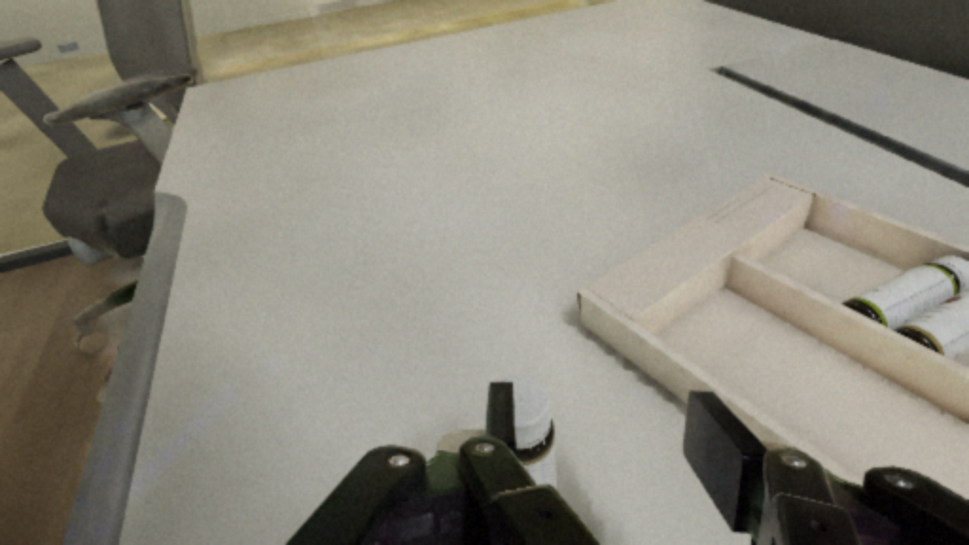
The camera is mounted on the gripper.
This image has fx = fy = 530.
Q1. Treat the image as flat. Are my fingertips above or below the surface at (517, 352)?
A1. Below.

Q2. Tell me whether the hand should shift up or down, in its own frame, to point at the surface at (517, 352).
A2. Down.

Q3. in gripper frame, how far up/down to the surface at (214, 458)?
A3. 7.0 cm down.

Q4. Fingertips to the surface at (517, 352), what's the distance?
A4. 13.6 cm.

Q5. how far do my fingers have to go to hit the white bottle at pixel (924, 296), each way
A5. 18.8 cm to the right, 1.0 cm up and 11.6 cm forward.

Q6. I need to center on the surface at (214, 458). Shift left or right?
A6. Left.

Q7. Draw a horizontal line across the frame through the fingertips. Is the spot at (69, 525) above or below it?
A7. Below.

